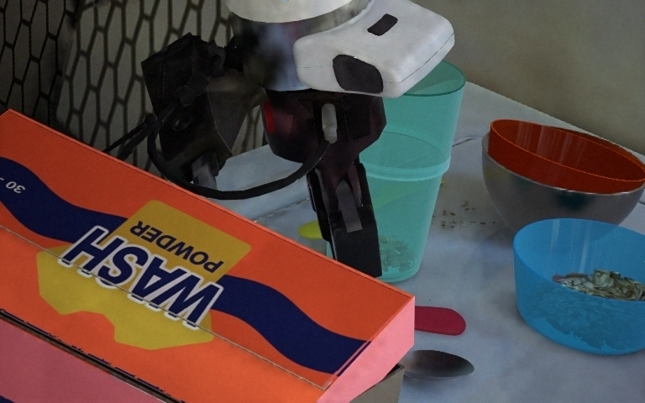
Question: Tell me the distance between the point at (x=67, y=7) and the red spoon near (x=450, y=320). A rough figure will do. Answer in a sentence.
Answer: I'd say 81 centimeters.

Question: Tell me the distance between the point at (x=301, y=356) and the metal spoon near (x=413, y=362). A rough figure will do. Answer in a sentence.
Answer: I'd say 48 centimeters.

Question: Tell me the distance between the blue bowl near (x=536, y=292) and the point at (x=305, y=334). A rough figure will do. Answer in a sentence.
Answer: I'd say 52 centimeters.

Question: Tell me the distance between the point at (x=369, y=74) and the point at (x=190, y=86). A rough figure will do. Answer in a sentence.
Answer: I'd say 10 centimeters.

